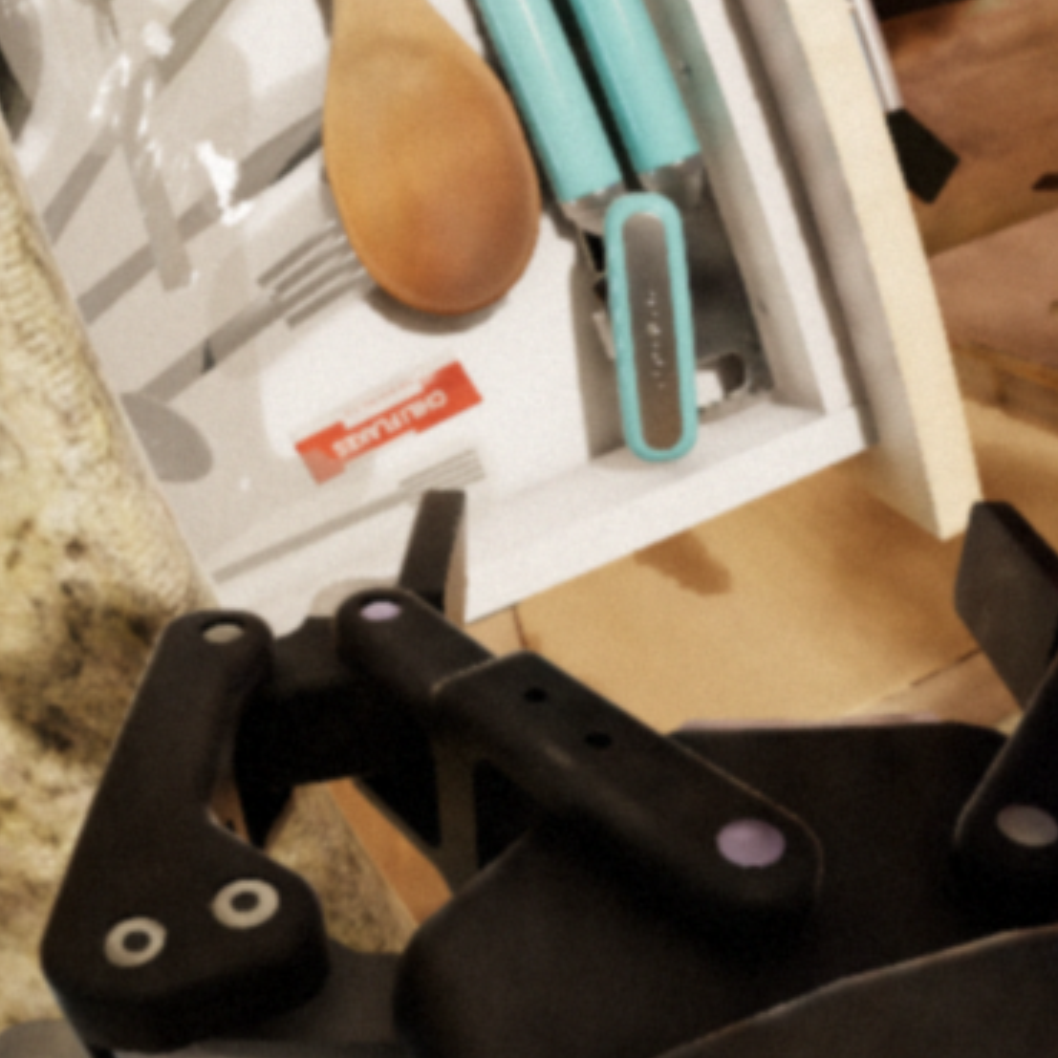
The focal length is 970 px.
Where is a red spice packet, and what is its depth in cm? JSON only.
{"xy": [371, 414], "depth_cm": 33.5}
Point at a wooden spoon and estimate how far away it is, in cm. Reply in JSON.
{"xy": [440, 113], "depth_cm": 30.3}
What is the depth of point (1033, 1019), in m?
0.036
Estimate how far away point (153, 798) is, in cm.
8.0
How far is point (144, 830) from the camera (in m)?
0.076
